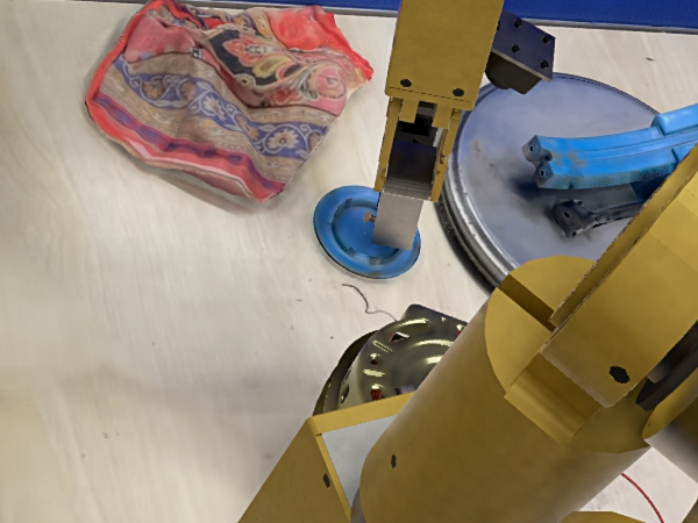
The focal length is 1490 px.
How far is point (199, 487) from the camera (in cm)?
68.7
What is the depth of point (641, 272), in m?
0.276
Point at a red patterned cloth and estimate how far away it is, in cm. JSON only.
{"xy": [144, 92], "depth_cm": 80.8}
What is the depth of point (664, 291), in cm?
27.5
